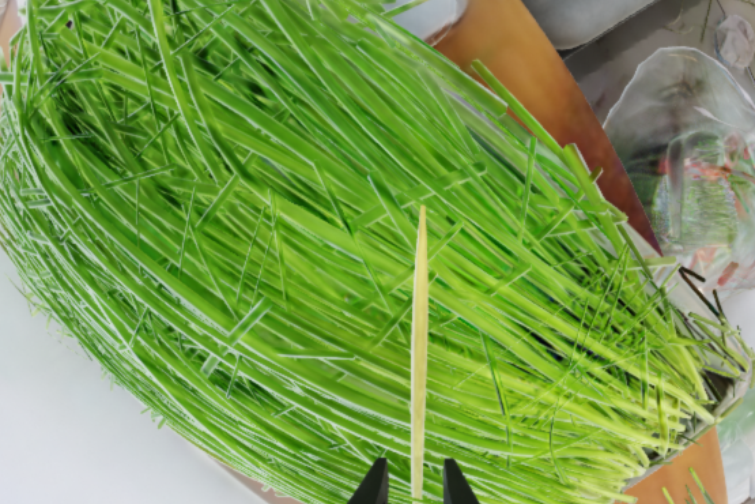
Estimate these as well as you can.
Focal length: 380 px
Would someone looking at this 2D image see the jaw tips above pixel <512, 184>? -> No.
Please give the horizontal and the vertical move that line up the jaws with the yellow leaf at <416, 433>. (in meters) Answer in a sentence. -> To aim the arm at the yellow leaf at <416, 433>, jog it 0.000m right and 0.008m up.
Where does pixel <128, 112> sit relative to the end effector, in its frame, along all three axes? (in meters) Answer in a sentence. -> The three-part move needed to put the fingertips on pixel <128, 112> is 0.113m left, 0.119m up and 0.033m forward.
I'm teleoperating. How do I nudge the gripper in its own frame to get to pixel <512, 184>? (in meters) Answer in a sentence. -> In the end effector's own frame, reaching pixel <512, 184> takes a move of 0.032m right, 0.089m up and 0.038m forward.
